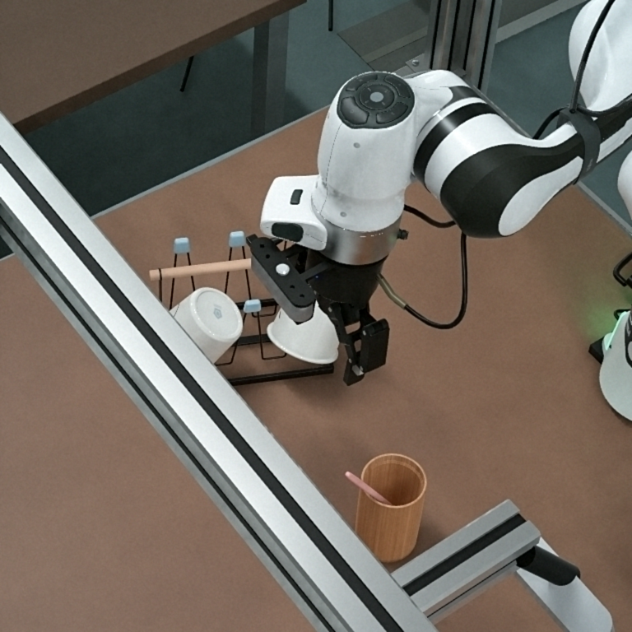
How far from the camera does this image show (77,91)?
9.509 feet

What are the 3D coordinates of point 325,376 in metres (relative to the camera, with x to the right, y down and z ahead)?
(0.013, 0.081, 2.586)

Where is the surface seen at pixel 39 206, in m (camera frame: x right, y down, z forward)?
(-0.171, -0.068, 1.192)

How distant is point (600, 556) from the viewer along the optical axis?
2430 millimetres

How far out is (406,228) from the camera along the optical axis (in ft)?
9.057

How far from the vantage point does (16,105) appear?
2873mm

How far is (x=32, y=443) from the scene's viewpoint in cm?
249.2

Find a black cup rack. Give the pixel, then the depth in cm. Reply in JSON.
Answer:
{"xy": [226, 266], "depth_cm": 247.2}

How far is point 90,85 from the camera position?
290.8 centimetres

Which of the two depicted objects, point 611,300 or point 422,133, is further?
point 611,300

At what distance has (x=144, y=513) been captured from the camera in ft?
7.985

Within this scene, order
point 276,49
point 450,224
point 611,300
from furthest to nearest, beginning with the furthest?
point 276,49 > point 611,300 > point 450,224

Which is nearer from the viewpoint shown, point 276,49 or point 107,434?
point 107,434

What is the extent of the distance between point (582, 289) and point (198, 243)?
1.789 feet

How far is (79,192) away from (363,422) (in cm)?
141.3

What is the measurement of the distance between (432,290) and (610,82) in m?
0.889

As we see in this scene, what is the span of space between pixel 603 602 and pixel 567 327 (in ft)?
1.430

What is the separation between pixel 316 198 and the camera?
1.803m
